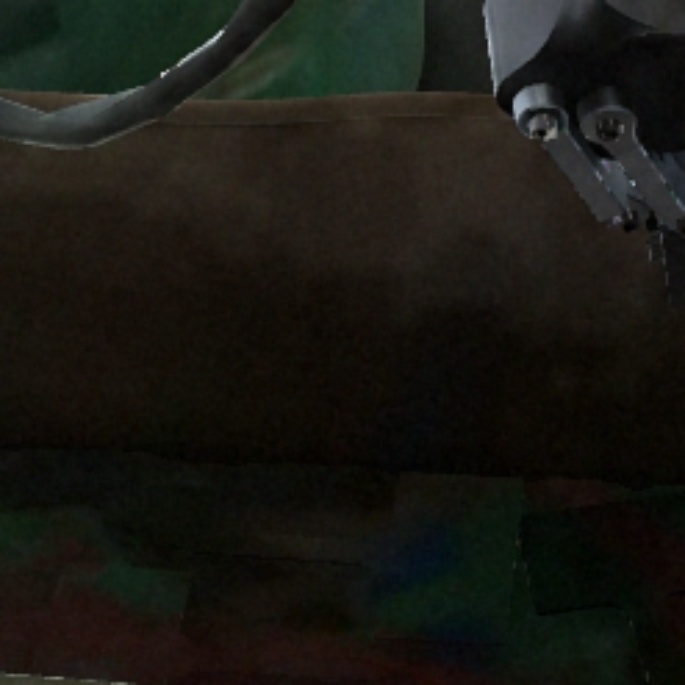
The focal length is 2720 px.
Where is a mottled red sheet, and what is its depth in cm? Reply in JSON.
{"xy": [98, 605], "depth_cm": 78.8}
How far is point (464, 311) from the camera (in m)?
0.789
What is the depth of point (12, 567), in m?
0.804
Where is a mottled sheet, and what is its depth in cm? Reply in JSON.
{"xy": [447, 564], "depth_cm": 80.0}
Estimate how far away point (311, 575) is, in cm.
80.4
